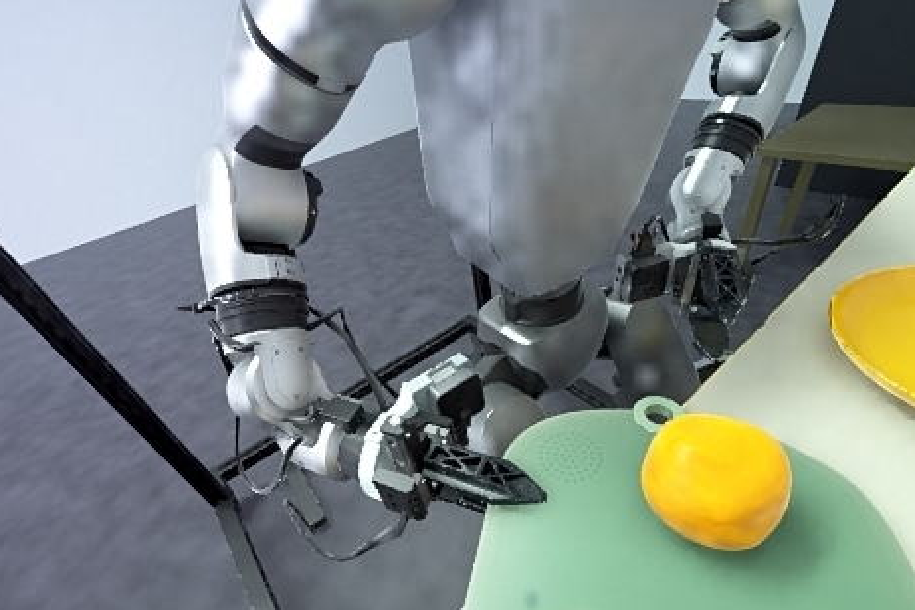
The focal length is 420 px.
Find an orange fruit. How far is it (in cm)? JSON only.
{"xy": [706, 462], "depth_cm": 19.2}
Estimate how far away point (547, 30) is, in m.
0.216
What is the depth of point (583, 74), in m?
0.235
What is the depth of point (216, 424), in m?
1.536
